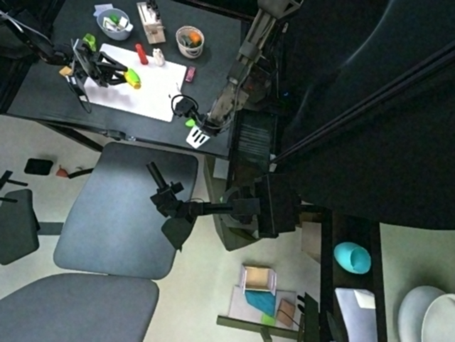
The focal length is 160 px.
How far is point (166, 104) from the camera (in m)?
0.670
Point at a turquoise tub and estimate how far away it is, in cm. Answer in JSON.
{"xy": [347, 258], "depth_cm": 58.9}
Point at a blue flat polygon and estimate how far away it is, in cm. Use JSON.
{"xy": [260, 301], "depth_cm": 119.2}
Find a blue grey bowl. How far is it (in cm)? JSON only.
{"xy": [99, 18], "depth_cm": 65.7}
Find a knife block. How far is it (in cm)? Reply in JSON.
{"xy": [148, 21], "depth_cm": 62.0}
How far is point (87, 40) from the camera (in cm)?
63.4
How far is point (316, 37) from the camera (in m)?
0.588
